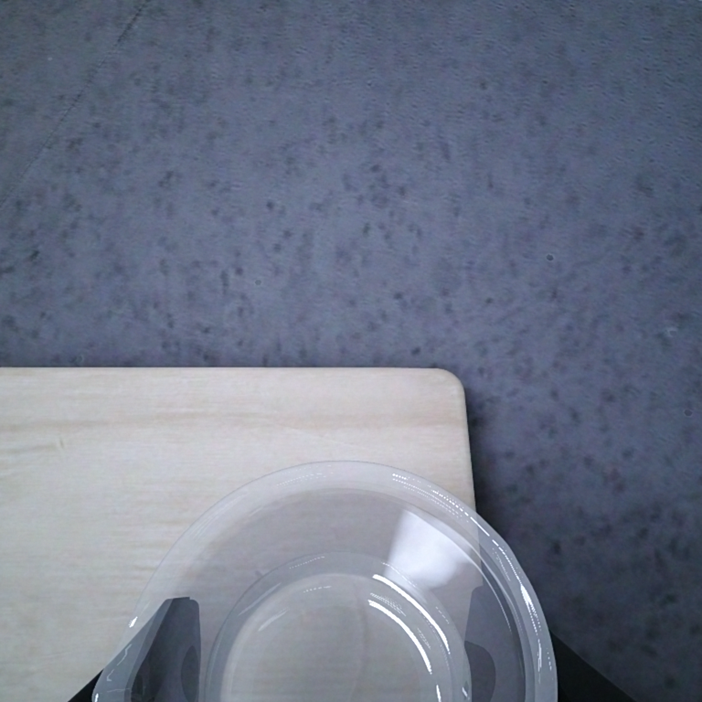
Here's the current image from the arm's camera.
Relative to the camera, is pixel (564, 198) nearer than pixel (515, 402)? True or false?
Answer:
false
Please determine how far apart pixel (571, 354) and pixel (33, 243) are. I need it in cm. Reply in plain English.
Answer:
Estimated: 17.0 centimeters.
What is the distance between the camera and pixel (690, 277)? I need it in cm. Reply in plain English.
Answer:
About 22.8 centimeters from the camera.
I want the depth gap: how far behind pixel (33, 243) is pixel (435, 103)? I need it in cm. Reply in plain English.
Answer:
Estimated 3.6 centimeters.
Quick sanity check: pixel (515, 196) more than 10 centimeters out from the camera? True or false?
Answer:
true
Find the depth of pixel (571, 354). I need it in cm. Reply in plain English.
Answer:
Approximately 21.3 centimeters.
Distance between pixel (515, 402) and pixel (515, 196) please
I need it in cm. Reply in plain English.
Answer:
My estimate is 7.7 centimeters.
